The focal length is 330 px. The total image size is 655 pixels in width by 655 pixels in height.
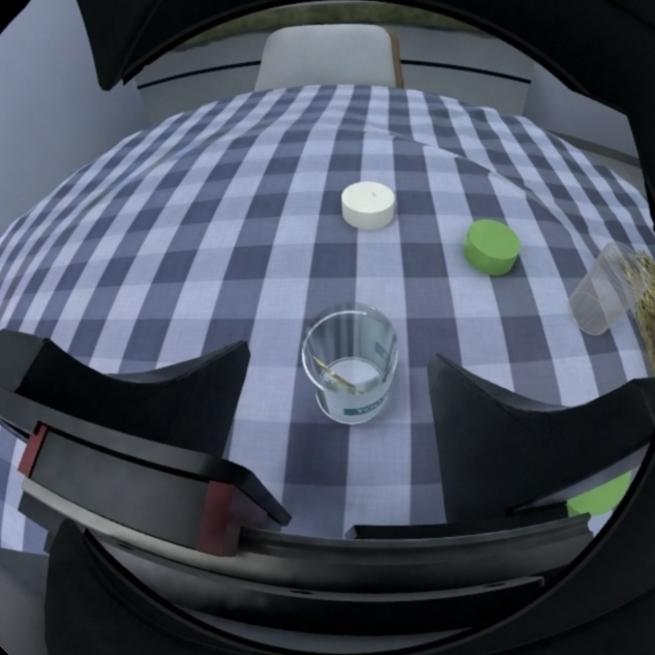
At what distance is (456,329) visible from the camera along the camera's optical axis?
23.5 cm

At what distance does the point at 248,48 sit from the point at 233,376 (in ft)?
5.886

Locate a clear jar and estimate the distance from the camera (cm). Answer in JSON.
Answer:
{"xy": [354, 330], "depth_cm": 19.2}

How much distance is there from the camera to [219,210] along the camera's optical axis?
32.7 cm

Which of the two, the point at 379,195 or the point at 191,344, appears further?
the point at 379,195

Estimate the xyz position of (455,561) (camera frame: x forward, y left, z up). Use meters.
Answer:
(0.028, -0.014, -0.026)

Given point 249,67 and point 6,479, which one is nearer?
point 6,479

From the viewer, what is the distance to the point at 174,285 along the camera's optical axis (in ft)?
0.911

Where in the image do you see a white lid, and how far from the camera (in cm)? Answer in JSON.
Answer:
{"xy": [358, 211], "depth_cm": 27.9}

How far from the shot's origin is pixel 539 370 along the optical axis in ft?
0.690

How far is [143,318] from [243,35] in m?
1.681

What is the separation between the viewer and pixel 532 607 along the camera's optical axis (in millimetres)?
9

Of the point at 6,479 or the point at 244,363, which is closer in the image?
the point at 244,363

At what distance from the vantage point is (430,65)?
117.8 centimetres

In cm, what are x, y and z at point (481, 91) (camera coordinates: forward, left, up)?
(124.1, -79.0, 119.5)

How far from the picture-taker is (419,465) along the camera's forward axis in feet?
0.618

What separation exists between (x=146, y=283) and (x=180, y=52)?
177.7cm

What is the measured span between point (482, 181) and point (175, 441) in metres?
0.389

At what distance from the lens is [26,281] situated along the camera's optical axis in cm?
31.2
